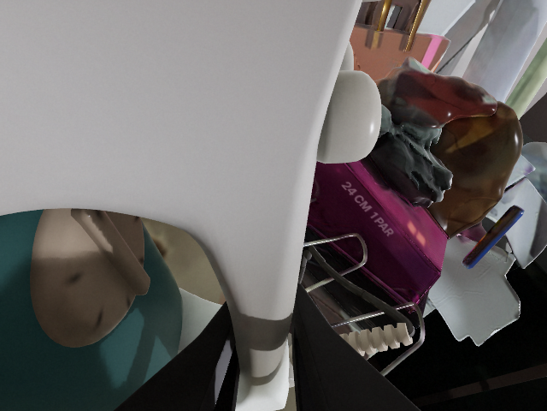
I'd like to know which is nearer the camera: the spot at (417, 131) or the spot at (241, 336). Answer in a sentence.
In the comparison between the spot at (417, 131) and the spot at (241, 336), the closer to the camera is the spot at (241, 336).
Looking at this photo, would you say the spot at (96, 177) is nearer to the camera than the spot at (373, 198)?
Yep
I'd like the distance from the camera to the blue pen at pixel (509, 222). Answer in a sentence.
Seen from the camera, the blue pen at pixel (509, 222) lies at a depth of 17.4 inches.
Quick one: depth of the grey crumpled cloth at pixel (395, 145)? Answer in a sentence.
Relative to the camera, the grey crumpled cloth at pixel (395, 145) sits at a depth of 15.6 inches.
